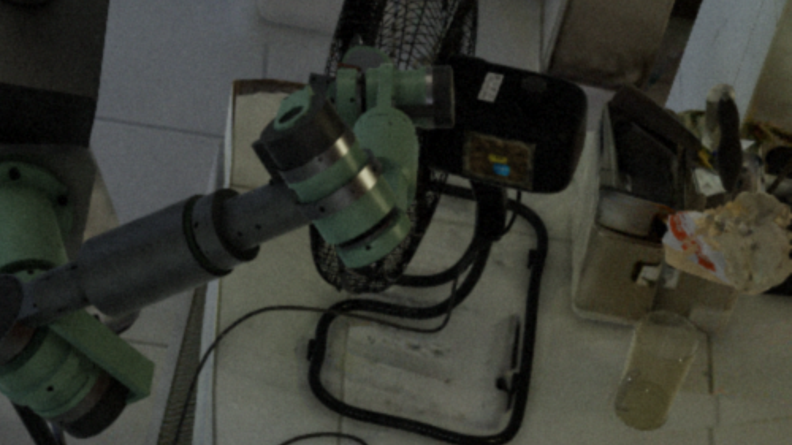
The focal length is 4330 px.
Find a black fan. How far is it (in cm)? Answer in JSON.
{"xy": [536, 143], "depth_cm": 436.1}
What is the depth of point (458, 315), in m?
4.637
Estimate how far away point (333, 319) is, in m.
4.590
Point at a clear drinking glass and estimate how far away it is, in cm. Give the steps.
Position in the image: (650, 390)
Opposite edges: (636, 428), (675, 313)
Size in the image = √((675 - 636)² + (428 - 313)²) = 121 px
Actual size ≈ 13.3 cm
Distance from the camera = focal length × actual size / size in the image = 4330 × 13.3 / 121 = 475.9 cm
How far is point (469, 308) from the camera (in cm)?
464.8
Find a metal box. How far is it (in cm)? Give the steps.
Position in the image: (623, 203)
Opposite edges: (596, 319), (646, 127)
Size in the image = √((646 - 596)² + (319 - 127)²) = 198 px
Actual size ≈ 21.6 cm
Distance from the camera = focal length × actual size / size in the image = 4330 × 21.6 / 198 = 472.4 cm
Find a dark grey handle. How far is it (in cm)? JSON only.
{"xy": [729, 135], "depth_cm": 449.5}
